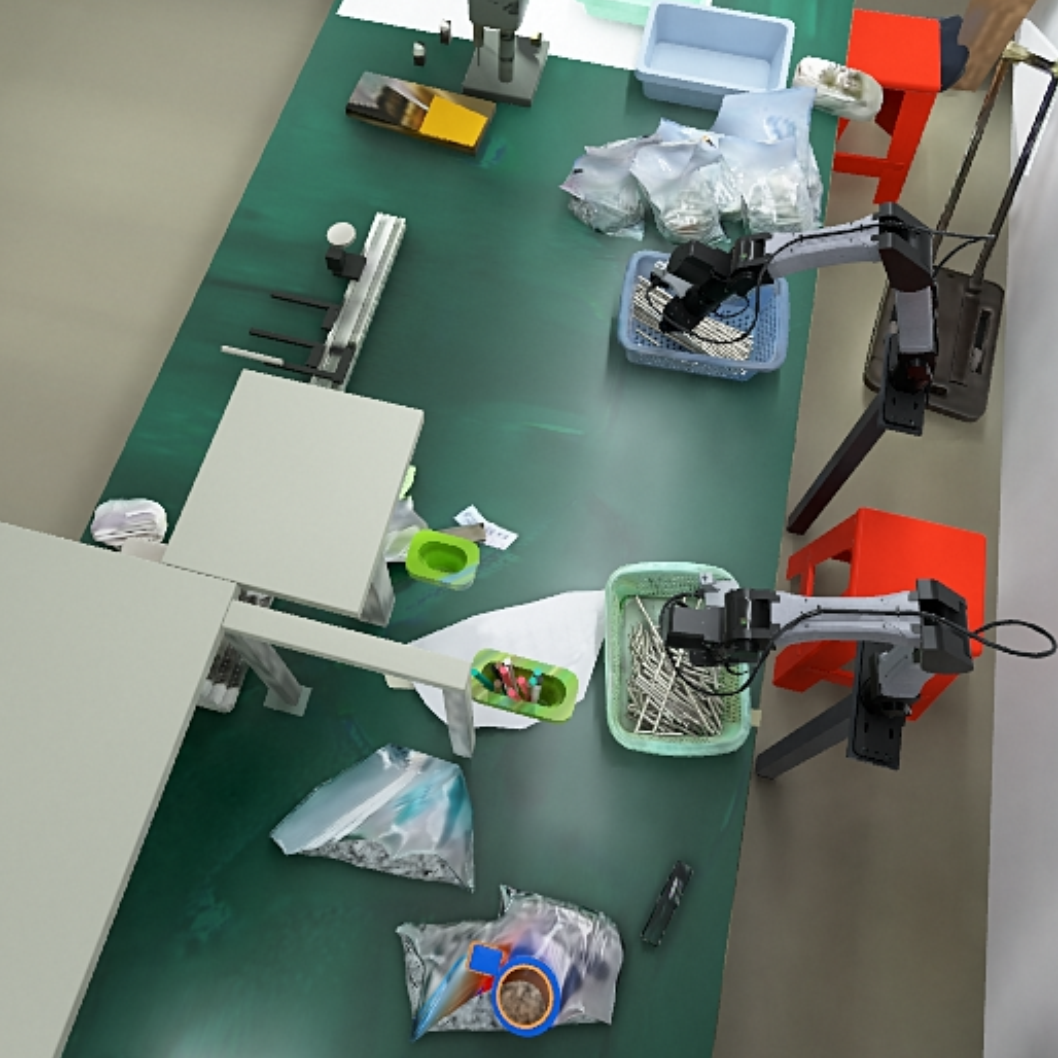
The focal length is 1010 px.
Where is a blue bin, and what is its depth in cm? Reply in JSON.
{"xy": [725, 64], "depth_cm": 229.9}
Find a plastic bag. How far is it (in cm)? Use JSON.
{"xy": [377, 826], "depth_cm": 153.9}
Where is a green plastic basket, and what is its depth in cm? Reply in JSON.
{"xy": [622, 620], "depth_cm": 171.1}
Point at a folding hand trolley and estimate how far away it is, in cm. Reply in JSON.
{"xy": [970, 334], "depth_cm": 274.1}
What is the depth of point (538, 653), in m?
1.685
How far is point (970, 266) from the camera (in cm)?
296.4
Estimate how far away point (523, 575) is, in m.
1.752
